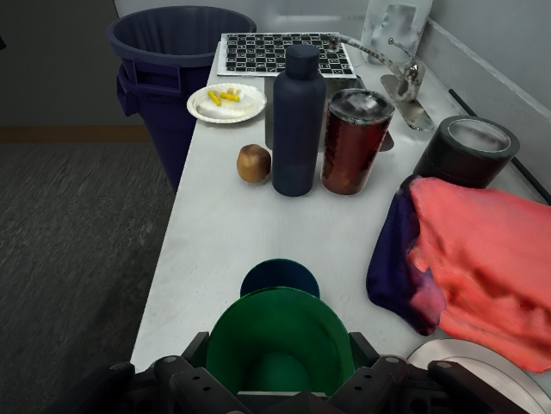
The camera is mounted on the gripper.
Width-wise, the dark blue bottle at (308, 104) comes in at 6.9 cm.
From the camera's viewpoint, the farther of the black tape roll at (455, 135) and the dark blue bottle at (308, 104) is the black tape roll.
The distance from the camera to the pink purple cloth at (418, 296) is 35.6 cm.
